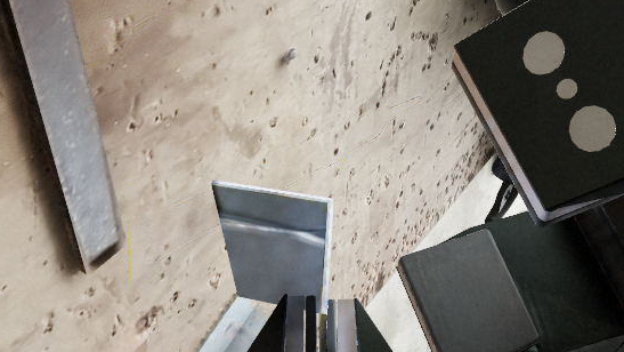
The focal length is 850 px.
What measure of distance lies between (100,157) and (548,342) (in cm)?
13.5

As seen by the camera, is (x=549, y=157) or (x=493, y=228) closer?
(x=549, y=157)

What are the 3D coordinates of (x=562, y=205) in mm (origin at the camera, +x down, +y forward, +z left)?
(3, 102, -30)

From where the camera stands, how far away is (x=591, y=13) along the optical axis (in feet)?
0.355

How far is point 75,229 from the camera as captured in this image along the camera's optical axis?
24.7 cm

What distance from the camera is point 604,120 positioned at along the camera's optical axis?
0.103 meters

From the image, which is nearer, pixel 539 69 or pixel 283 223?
pixel 539 69

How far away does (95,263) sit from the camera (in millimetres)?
259

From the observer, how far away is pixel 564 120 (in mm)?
105

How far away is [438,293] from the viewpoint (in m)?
0.176

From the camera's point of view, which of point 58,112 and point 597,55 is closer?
point 597,55

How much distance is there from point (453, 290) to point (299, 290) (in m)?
0.037

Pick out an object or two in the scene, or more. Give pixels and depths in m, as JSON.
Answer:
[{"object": "grey metal file", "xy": [38, 24], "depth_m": 0.210}, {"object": "grey metal offcut", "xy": [283, 247], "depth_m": 0.141}]

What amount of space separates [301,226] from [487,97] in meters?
0.038

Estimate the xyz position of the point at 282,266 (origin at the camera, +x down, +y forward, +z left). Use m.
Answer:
(0.016, 0.149, 0.005)

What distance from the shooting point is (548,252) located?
187 mm

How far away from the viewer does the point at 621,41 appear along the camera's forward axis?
0.105m
